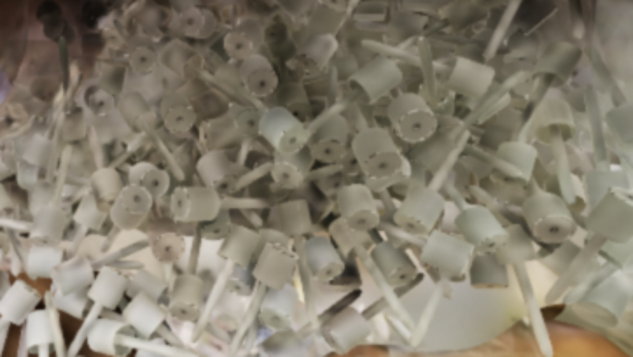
Of pixel (228, 123) and pixel (614, 354), the camera is farther from pixel (614, 354).
In this image, the depth of pixel (277, 235) is roughly 29 centimetres.
The depth at pixel (448, 14) is 33 centimetres.
